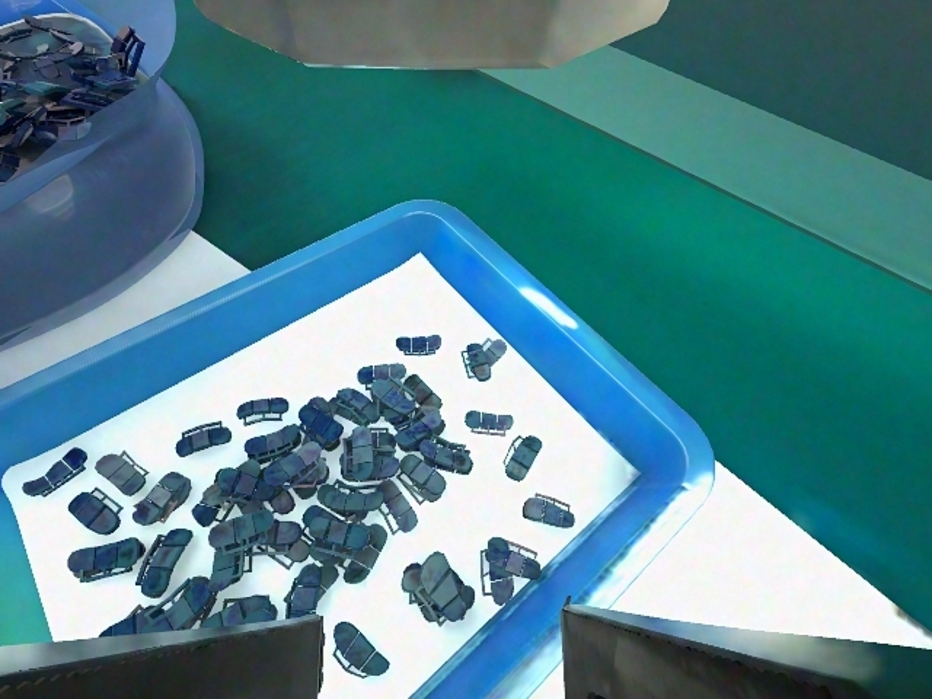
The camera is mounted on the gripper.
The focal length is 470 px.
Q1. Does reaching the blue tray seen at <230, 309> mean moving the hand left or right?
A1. Left

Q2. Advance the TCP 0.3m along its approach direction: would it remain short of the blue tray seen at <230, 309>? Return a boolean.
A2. False

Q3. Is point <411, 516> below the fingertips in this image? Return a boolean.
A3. False

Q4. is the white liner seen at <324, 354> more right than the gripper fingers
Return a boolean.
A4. False

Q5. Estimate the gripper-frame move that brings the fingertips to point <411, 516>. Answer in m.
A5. Left by 0.024m, down by 0.016m, forward by 0.156m

